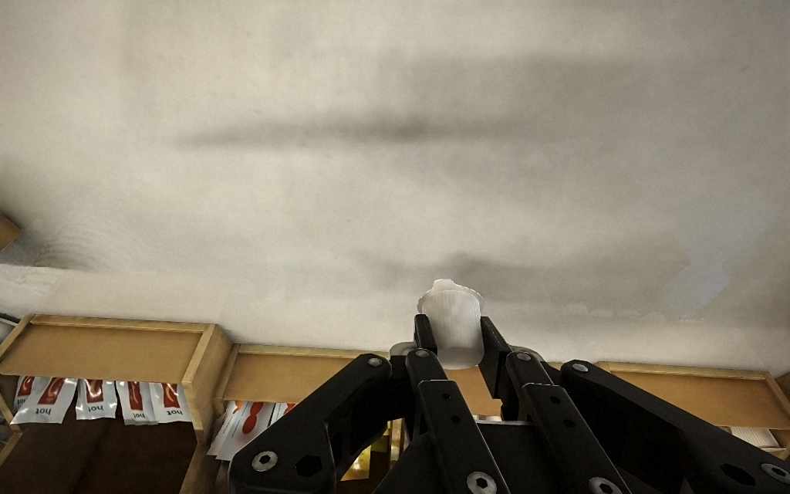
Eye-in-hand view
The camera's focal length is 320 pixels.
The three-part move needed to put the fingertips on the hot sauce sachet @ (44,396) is 31.3cm left, 9.6cm down and 7.8cm forward.
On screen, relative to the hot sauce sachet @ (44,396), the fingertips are higher.
